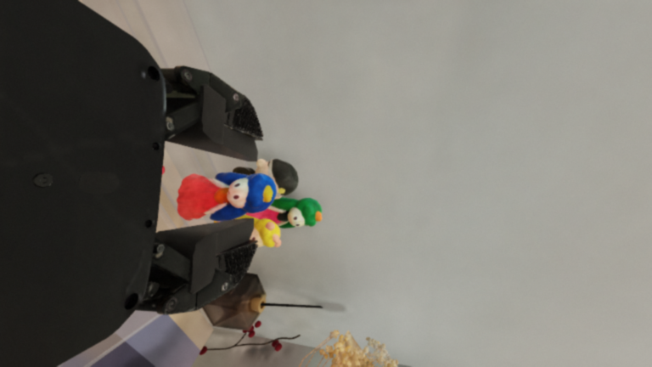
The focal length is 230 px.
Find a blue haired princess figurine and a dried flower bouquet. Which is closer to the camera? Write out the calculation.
Blue haired princess figurine: at (225, 193), depth ≈ 21.7 cm
Dried flower bouquet: at (344, 355), depth ≈ 19.5 cm
Comparison: 19.5 < 21.7
Closer: dried flower bouquet
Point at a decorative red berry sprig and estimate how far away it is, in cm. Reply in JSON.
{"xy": [277, 343], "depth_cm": 41.5}
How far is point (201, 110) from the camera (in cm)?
11.0
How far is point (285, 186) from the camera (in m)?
0.248
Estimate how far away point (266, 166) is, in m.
0.241
